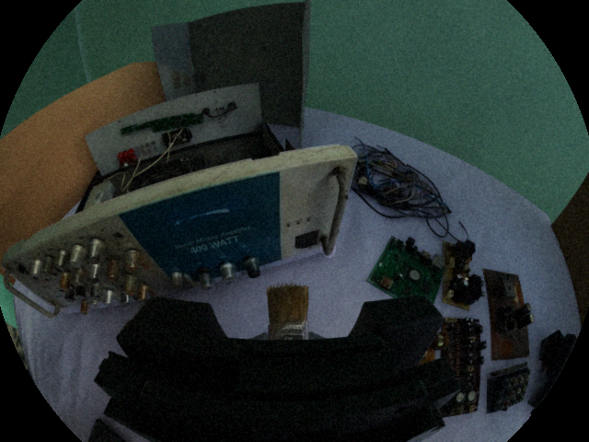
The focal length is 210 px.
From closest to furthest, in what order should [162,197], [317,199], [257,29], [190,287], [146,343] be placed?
1. [146,343]
2. [162,197]
3. [317,199]
4. [190,287]
5. [257,29]

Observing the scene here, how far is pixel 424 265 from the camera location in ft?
0.850

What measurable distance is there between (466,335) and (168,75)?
86.4 centimetres

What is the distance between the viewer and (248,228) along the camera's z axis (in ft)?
0.614

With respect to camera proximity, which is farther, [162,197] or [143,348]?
[162,197]

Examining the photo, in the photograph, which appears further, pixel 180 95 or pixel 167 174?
pixel 180 95

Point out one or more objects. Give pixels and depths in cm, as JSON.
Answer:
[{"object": "green circuit board", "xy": [393, 267], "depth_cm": 25.8}, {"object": "brown circuit board", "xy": [502, 332], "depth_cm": 16.7}, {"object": "paint brush", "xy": [293, 318], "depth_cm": 14.6}, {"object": "yellow circuit board", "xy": [456, 270], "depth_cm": 24.6}]

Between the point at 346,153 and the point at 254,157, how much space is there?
277mm

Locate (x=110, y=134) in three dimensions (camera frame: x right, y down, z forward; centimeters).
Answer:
(-41.5, -19.5, 32.1)

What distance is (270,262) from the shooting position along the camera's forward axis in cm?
24.4

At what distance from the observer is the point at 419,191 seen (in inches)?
13.84

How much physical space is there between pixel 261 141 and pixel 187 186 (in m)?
0.355

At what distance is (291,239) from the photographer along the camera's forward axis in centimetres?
22.4

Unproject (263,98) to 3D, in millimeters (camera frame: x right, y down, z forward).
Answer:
(-84, -331, 504)

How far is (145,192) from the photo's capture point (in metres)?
0.132

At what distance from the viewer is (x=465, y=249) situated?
0.253 metres

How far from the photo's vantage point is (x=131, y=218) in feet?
0.423

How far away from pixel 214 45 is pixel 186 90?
0.176m
